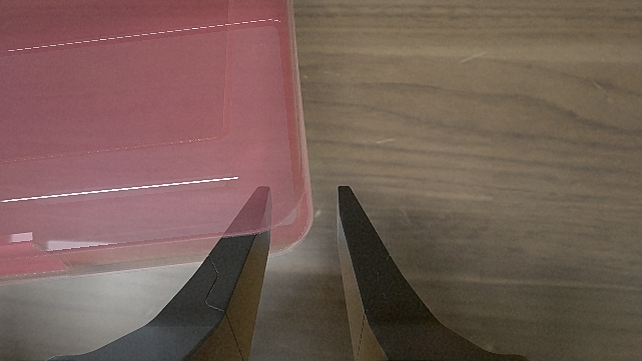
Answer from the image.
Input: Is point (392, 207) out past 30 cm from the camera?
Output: no
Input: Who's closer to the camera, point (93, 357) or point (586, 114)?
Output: point (93, 357)
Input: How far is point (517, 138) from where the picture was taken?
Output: 18.5 cm
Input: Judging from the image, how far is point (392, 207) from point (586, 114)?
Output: 10.2 cm
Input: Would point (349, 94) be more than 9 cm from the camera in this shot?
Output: yes
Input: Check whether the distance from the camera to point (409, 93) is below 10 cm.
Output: no
